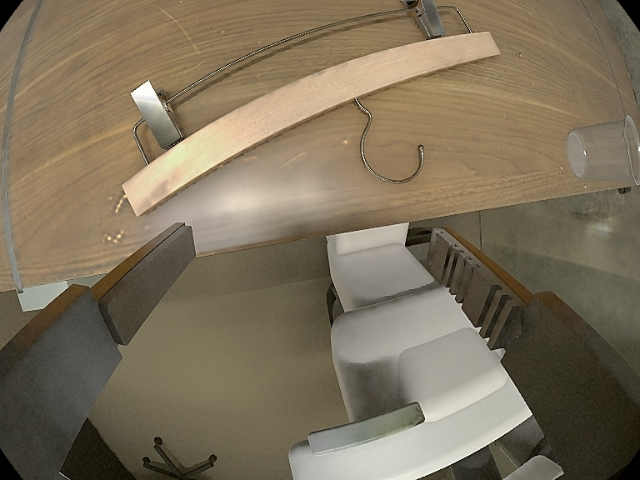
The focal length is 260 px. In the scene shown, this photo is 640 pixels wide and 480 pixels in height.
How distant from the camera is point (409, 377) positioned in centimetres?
33.6

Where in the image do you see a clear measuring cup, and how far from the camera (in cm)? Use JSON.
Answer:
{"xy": [586, 157], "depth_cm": 18.1}

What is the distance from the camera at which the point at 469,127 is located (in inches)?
7.48

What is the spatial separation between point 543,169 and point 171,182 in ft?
1.155

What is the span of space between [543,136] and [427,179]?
182 millimetres

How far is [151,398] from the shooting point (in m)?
1.067

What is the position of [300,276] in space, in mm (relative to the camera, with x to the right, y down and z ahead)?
(-81, 150, 1083)

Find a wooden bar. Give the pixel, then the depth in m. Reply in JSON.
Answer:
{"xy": [328, 84], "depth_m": 0.158}

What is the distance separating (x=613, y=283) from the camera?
0.448m

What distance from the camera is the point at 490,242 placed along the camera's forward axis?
3.603 feet

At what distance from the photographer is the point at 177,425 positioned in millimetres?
1109

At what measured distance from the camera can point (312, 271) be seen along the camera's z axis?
108.7 centimetres

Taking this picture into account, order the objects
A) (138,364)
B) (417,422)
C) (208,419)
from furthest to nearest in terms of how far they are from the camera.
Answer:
(208,419)
(138,364)
(417,422)

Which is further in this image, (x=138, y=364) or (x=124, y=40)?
(x=138, y=364)

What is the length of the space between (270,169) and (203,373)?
1269 millimetres

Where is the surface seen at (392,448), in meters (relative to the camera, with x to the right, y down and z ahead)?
(0.094, 0.273, 0.259)

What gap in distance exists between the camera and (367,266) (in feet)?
1.956

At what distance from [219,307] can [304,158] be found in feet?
3.392
